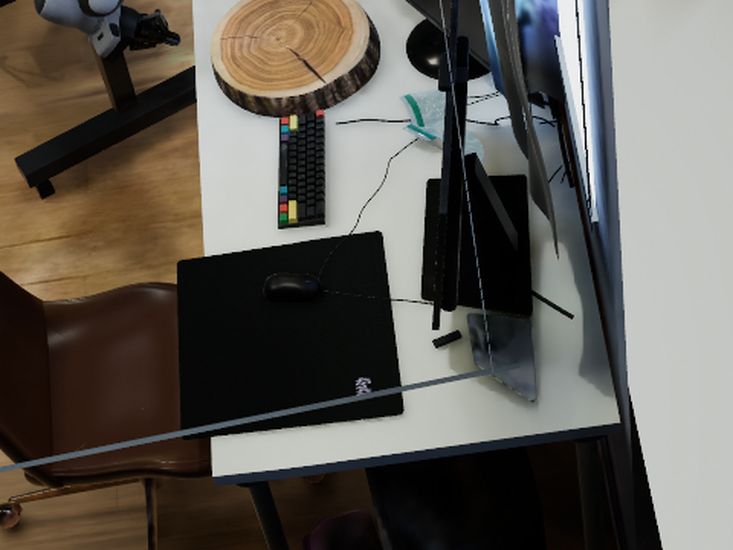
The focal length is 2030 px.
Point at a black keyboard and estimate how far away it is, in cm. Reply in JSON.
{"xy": [301, 196], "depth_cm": 408.9}
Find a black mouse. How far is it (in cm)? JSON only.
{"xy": [304, 287], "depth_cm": 393.9}
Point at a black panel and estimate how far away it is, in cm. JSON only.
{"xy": [500, 289], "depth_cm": 388.3}
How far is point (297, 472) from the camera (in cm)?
374.4
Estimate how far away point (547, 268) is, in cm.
390.6
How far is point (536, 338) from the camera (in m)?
3.81
